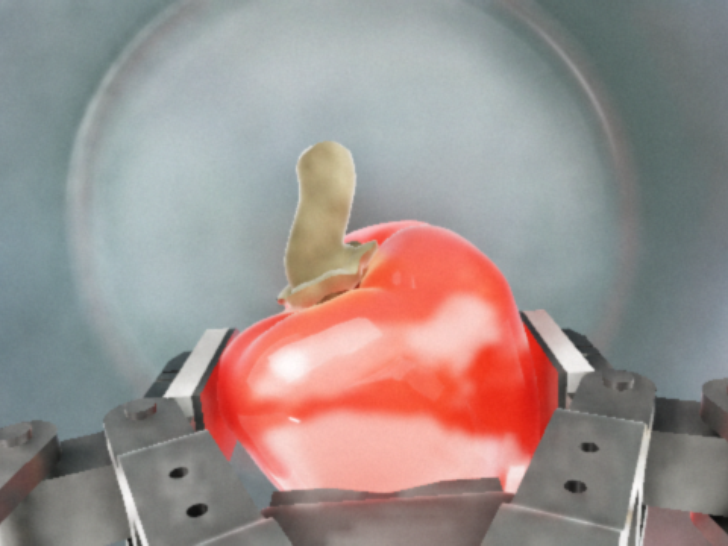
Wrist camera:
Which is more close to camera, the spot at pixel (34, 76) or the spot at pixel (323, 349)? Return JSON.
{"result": "spot at pixel (323, 349)"}
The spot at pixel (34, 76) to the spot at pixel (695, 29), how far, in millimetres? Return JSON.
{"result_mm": 131}
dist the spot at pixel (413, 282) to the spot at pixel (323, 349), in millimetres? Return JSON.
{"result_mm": 21}
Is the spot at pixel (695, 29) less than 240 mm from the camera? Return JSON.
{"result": true}
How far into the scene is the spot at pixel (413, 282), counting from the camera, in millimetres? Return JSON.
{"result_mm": 121}
